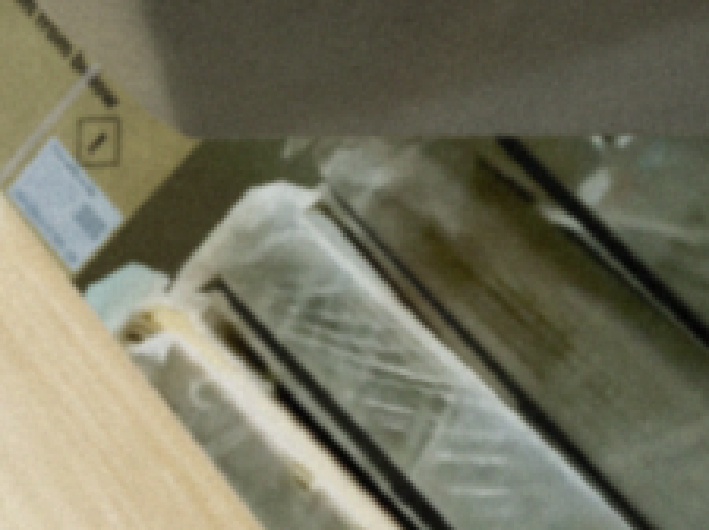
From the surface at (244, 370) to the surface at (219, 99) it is 0.696 m.
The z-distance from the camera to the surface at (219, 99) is 0.021 m.
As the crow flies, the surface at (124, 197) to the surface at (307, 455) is 0.512 m.
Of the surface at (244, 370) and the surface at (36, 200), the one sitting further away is the surface at (36, 200).
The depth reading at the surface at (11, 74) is 0.975 m.
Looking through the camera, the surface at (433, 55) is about 0.019 m away.
